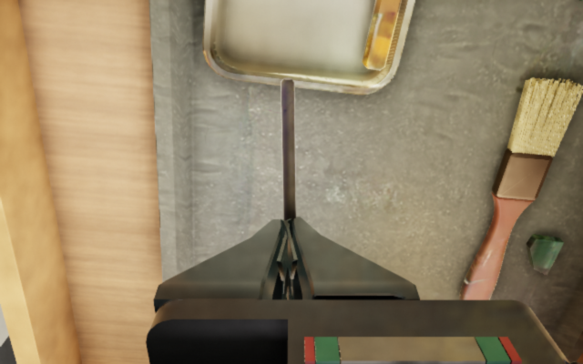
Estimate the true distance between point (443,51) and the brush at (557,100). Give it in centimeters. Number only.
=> 6.5
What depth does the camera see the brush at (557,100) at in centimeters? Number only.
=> 22.9
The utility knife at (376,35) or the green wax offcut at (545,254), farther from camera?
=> green wax offcut
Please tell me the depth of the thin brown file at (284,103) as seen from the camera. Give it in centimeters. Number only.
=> 13.6
